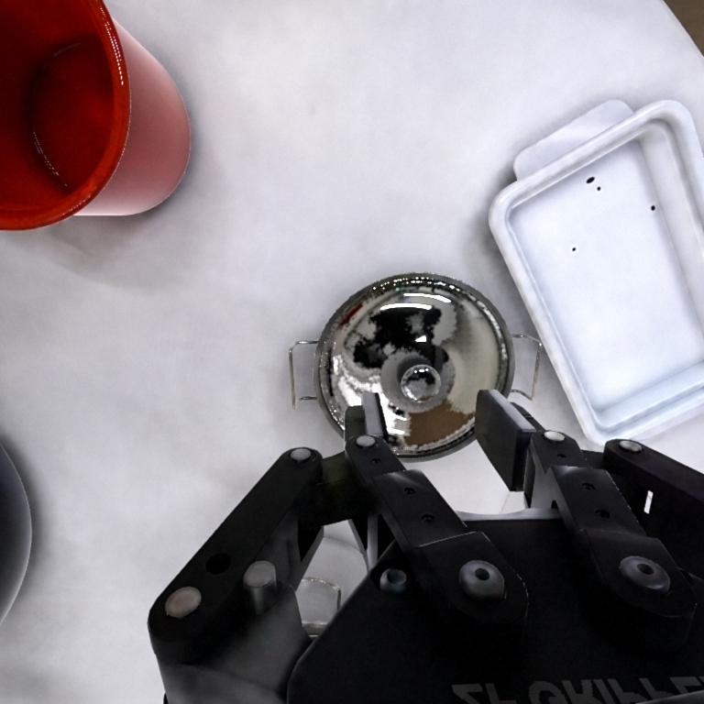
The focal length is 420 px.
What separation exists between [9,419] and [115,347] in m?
0.082

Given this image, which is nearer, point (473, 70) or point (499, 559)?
point (499, 559)

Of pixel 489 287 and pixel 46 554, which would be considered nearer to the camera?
pixel 489 287

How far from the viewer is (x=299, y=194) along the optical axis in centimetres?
21.7

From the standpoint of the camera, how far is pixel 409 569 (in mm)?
79

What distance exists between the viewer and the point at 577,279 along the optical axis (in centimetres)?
23.2

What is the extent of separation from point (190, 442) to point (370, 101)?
8.45 inches

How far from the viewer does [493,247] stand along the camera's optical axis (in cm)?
22.7

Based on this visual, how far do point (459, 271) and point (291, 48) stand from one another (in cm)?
13.6

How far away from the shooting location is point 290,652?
0.225 feet

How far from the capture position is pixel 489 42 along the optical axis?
0.199 m

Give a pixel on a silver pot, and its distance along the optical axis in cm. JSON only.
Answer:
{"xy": [506, 393], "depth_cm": 21.2}

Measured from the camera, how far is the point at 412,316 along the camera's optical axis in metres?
0.194

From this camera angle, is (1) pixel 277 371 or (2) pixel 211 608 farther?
(1) pixel 277 371

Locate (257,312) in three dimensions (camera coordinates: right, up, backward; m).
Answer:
(-0.053, 0.022, -0.234)

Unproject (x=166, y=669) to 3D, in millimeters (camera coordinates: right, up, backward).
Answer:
(-30, -51, -67)

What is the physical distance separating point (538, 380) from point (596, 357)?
0.035 meters

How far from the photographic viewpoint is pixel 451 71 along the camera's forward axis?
0.662 feet
